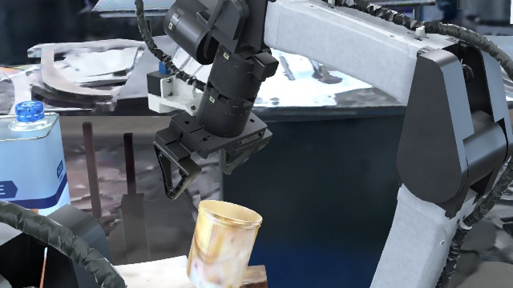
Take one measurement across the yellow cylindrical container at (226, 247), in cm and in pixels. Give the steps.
True span: about 8.7 cm
Endpoints: (192, 240), (250, 252)
Span in pixels = sqrt((250 - 192)^2 + (252 - 240)^2) = 59 px
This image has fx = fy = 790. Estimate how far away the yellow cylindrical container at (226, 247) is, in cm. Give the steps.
Distance = focal length * true span / span in pixels = 790 * 8.7 / 59 = 116.5 cm
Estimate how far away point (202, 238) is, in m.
1.139
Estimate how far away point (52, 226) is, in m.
0.344
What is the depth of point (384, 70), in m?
0.688
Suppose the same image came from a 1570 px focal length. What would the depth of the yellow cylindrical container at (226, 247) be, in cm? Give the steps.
Distance = focal length * true span / span in pixels = 1570 * 8.7 / 59 = 231.5 cm
